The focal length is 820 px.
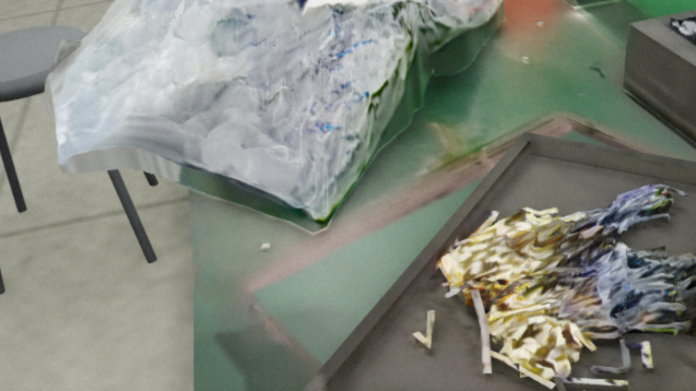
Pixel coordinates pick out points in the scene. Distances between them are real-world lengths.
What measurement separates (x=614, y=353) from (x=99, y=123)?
0.377 metres

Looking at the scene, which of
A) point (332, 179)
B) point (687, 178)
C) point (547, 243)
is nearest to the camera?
point (547, 243)

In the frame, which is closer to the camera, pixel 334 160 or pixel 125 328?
pixel 334 160

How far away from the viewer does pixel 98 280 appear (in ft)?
5.597

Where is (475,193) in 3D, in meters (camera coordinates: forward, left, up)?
(0.453, -0.071, 0.001)

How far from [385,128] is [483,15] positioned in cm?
17.4

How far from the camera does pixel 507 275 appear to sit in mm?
394

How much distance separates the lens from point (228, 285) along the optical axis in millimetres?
451

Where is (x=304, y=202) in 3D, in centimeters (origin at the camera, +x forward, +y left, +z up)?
(48.8, 2.6, -0.4)

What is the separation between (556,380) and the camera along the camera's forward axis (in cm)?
34.3

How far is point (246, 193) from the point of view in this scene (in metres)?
0.507

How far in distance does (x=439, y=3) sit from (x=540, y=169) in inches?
7.20

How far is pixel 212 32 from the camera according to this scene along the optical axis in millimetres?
540

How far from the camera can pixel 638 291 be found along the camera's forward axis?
37.2cm

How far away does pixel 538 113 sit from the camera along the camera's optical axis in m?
0.571

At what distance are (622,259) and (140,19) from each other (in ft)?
1.143

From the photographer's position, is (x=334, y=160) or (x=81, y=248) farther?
(x=81, y=248)

